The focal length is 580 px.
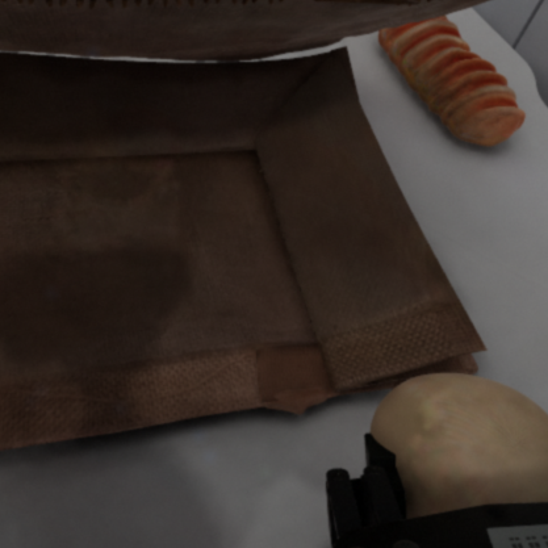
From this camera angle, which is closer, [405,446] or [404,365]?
[405,446]

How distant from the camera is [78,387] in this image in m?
0.263

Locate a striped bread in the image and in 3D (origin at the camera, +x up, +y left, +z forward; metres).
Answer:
(457,88), at (0.135, -0.134, 0.418)

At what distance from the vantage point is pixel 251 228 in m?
0.341

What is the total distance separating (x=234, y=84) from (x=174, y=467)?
9.98 inches

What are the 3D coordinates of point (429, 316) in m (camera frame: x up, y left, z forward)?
(-0.021, -0.078, 0.298)

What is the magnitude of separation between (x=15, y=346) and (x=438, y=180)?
0.943 feet

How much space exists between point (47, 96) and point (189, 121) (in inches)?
3.51

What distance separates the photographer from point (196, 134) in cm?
36.9

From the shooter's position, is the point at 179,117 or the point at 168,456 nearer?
the point at 168,456

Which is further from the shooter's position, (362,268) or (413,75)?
(413,75)

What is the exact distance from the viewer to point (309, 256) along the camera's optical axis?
328 millimetres

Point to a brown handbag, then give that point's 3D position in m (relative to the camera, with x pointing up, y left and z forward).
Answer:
(178, 218), at (0.032, 0.056, 0.333)

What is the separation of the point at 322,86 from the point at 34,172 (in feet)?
0.651

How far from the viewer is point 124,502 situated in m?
0.251

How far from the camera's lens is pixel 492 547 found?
4.86 inches

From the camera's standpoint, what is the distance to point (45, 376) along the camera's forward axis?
0.264 meters

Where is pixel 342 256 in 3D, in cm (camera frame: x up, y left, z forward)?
(1.0, -3.8, 32.5)

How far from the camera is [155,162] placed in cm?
35.7
